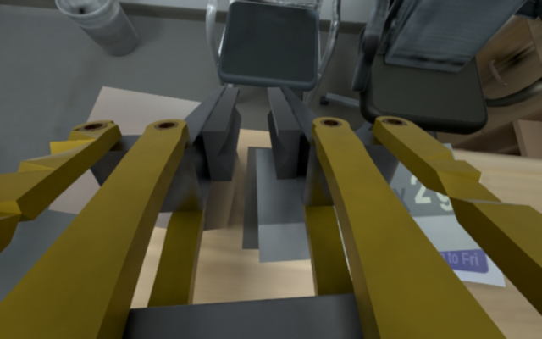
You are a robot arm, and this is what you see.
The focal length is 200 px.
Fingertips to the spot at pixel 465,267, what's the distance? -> ~36.2 cm
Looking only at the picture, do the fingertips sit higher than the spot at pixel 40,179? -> yes
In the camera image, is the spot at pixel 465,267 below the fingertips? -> yes
